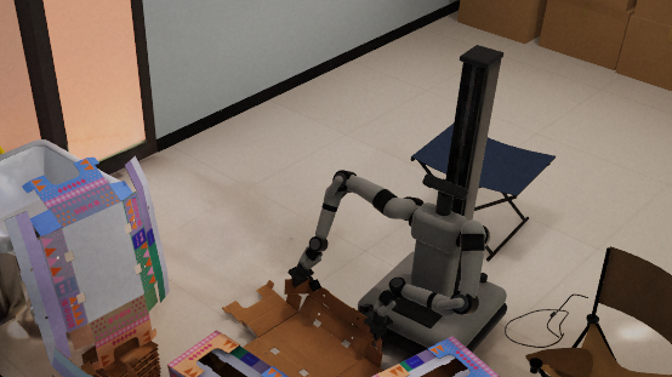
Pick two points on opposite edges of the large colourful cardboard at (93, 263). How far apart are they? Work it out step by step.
Actual size ≈ 65.6 cm
Opposite edges: (69, 180), (118, 346)
Apparent size = √((118 − 69)² + (346 − 180)²) = 173 px
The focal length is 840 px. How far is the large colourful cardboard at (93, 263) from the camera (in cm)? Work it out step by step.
Distance = focal length × actual size ÷ apparent size = 840 × 65.6 ÷ 173 = 318.5 cm
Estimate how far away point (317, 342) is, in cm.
355.2
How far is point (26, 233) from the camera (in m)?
2.797
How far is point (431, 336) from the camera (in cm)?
332.0
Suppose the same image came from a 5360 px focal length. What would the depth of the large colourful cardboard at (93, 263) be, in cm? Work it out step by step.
Distance = focal length × actual size ÷ apparent size = 5360 × 65.6 ÷ 173 = 2032.5 cm
